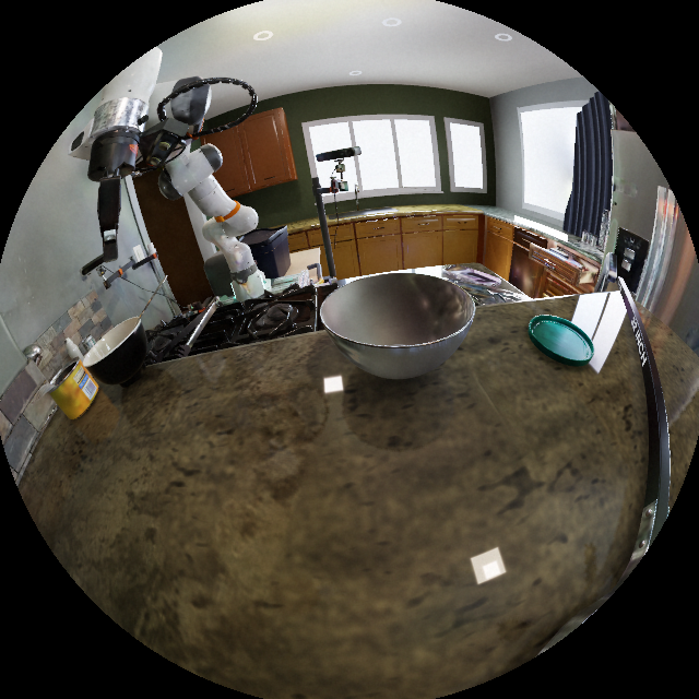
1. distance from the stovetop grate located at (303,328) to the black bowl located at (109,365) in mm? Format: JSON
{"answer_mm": 371}
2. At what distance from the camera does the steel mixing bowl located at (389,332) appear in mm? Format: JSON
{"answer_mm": 249}
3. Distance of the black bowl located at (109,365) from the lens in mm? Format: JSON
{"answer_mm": 202}
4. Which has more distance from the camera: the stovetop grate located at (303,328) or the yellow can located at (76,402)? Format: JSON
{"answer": "stovetop grate"}
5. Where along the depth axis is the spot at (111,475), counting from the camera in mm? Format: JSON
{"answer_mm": 139}
